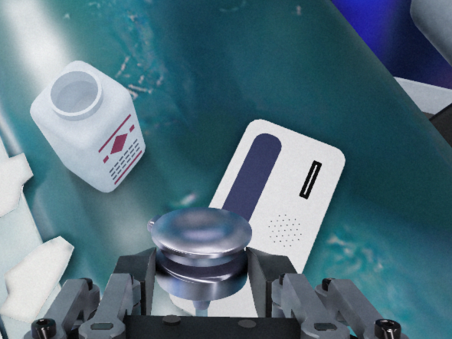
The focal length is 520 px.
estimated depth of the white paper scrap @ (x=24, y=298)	370 millimetres
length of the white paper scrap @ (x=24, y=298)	65 millimetres
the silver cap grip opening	40 millimetres
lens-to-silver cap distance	201 millimetres
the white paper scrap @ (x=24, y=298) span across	35 millimetres
